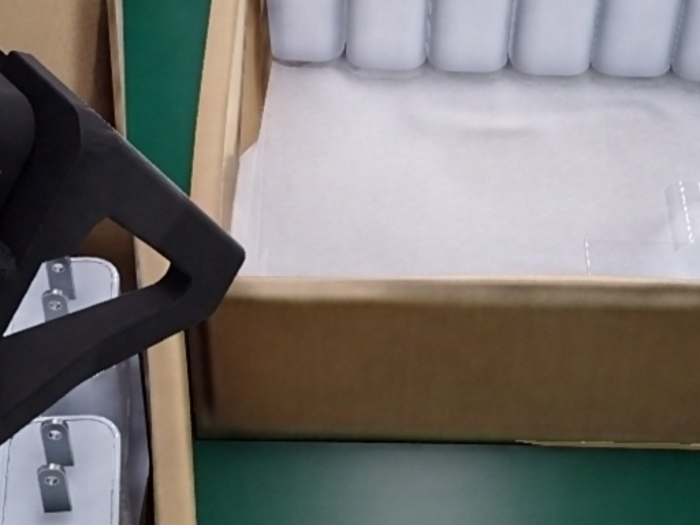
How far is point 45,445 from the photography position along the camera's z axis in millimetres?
358

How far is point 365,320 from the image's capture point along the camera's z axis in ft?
1.305

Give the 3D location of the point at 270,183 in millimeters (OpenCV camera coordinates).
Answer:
(-25, -24, 495)

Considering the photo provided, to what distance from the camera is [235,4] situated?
1.543ft

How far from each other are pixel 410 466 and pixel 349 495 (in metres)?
0.019

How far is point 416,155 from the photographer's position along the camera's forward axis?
509mm

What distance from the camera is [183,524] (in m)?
0.333

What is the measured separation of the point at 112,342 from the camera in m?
0.264

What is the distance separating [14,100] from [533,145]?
320 mm

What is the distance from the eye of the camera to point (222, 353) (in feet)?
1.332

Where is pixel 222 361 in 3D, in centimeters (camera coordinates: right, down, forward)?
(-3.2, 2.5, 40.8)

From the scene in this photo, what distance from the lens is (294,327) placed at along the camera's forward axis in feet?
1.311

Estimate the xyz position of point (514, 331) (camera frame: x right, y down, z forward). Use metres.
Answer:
(0.041, 0.017, 0.401)

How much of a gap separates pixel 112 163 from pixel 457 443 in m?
0.228

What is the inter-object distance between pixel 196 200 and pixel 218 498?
0.255 feet

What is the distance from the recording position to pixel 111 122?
0.433 m
